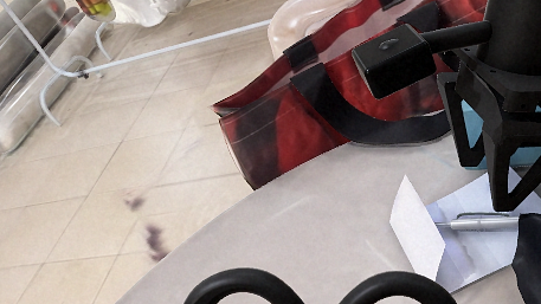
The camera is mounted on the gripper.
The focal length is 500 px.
Operator: Does the gap between the lens and the silver pen at <483, 224> exceed 7 inches?
A: No B: Yes
Robot: B
Operator: Along the viewing direction, how far away is pixel <301, 56>?
A: 24 inches B: 11 inches
Robot: A
Operator: What is the distance between the silver pen at <483, 224> and pixel <534, 299>, measured point to point?
A: 4 inches B: 5 inches
Robot: A
Operator: For this photo, is pixel <504, 2> or pixel <255, 282> closer to the camera?
A: pixel <504, 2> B: pixel <255, 282>
Robot: B
Operator: Please report the distance between the lens and pixel <535, 83>.
A: 11 inches B: 22 inches
Robot: A
Operator: Pixel <279, 120> — depth?
A: 15 inches B: 11 inches C: 30 inches D: 22 inches
Robot: D
